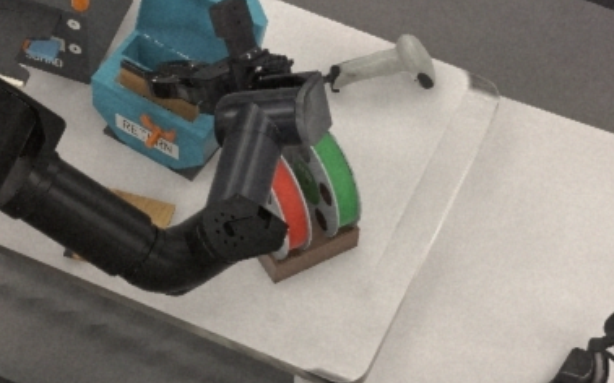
The distance from the camera to the black scanner stand @ (582, 375) is 2.95 metres.
The spot at pixel (483, 252) appears at a camera distance of 3.09 metres.
The estimated distance from the spot at pixel (483, 252) to the black scanner stand @ (582, 375) is 0.26 metres.
From the viewpoint of this photo, the spot at pixel (15, 120) is 2.34 metres away.
Ranking the spot at pixel (268, 297) and the spot at pixel (17, 336) by depth, the farther comes out as the spot at pixel (17, 336).
Between the spot at pixel (108, 205) and the spot at pixel (168, 55), the one lying at greater depth is the spot at pixel (168, 55).
